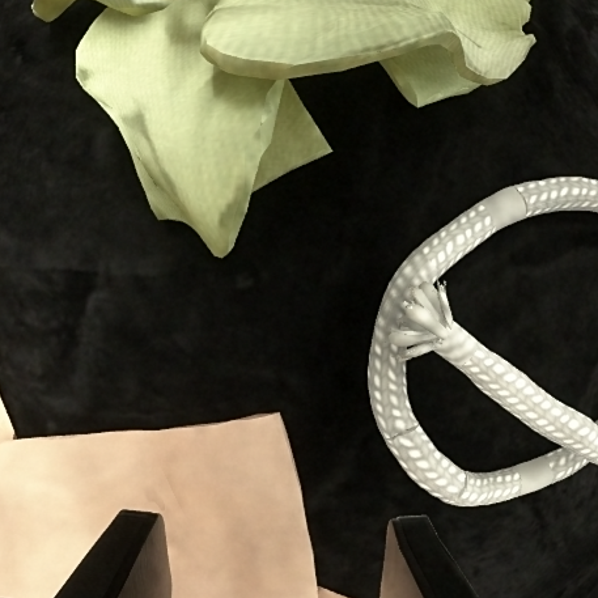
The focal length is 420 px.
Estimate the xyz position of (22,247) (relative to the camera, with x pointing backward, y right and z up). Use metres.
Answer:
(-0.141, -0.111, 0.019)

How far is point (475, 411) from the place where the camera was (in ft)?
0.48

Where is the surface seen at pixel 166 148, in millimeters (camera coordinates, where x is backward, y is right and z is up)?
(-106, -37, 42)

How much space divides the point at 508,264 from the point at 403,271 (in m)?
0.05

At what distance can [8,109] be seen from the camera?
0.14 meters

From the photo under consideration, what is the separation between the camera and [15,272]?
14.1 centimetres

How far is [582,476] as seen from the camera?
149mm

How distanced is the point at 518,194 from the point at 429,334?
0.07 m

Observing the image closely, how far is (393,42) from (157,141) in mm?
70

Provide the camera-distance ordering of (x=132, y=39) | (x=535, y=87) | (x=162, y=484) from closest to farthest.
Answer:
(x=132, y=39) < (x=162, y=484) < (x=535, y=87)

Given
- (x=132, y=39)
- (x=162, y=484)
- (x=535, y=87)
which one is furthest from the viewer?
(x=535, y=87)

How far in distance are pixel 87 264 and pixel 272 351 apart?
77 millimetres

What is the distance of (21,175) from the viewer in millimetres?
142

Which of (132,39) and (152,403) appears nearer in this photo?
(132,39)

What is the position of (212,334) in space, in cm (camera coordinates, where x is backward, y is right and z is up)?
(-14.1, -3.0, -1.2)

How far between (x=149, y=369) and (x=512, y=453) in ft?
0.48

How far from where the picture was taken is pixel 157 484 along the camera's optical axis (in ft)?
0.45

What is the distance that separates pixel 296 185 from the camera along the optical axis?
0.15 m

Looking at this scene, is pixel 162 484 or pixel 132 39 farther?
pixel 162 484

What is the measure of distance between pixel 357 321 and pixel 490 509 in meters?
0.10

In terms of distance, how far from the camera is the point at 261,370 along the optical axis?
141mm

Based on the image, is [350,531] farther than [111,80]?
Yes

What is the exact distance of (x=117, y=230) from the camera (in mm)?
141
